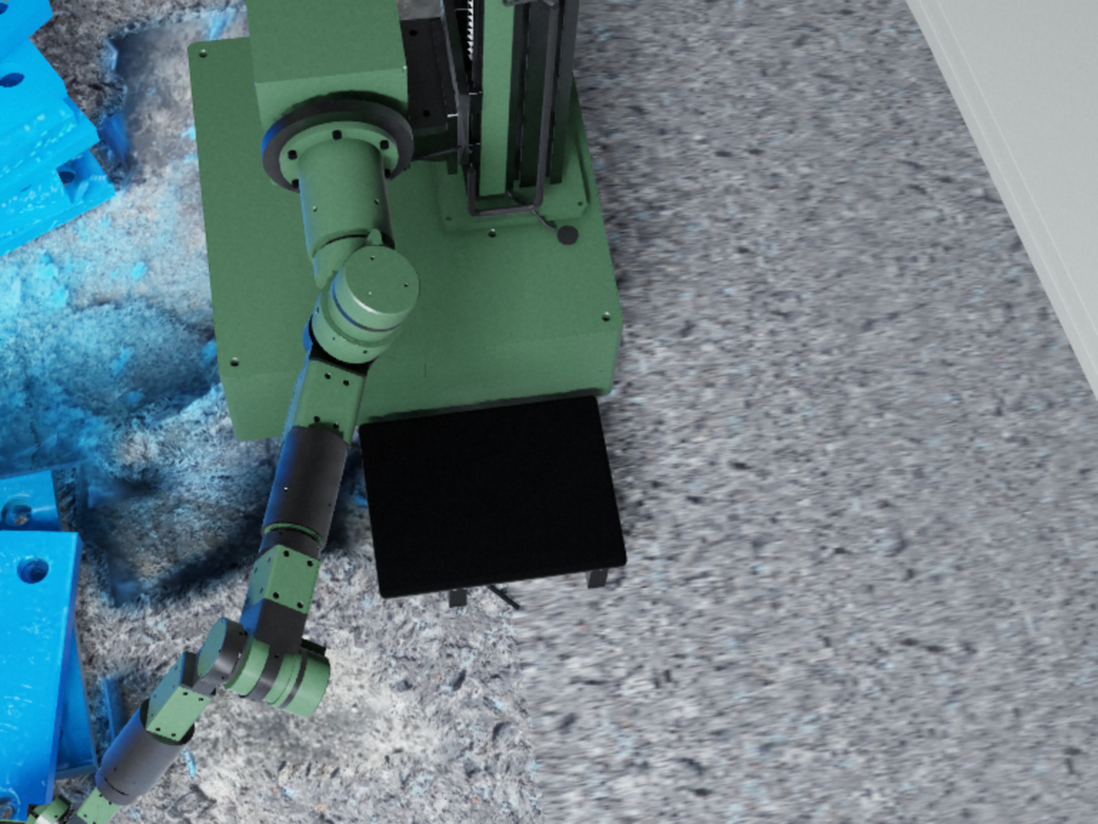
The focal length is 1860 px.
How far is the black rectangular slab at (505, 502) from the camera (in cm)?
239.1
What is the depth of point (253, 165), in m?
2.428
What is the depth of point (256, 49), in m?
1.981
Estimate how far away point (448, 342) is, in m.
2.330
